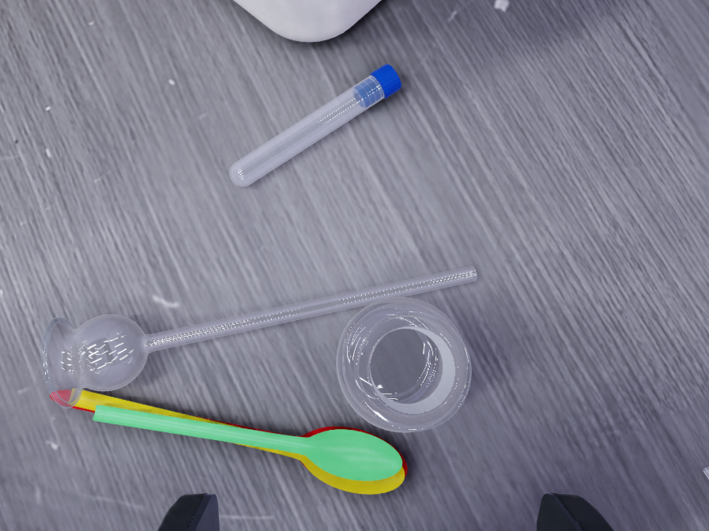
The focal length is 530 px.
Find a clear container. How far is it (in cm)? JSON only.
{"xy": [401, 351], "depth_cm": 22.1}
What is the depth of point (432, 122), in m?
0.248
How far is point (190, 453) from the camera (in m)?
0.220
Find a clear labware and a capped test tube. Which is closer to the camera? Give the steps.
Clear labware: pixel (111, 365), depth: about 19.8 cm
Capped test tube: pixel (342, 112), depth: about 23.6 cm
Comparison: 19.8 < 23.6
Closer to the camera: clear labware
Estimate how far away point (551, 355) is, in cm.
22.8
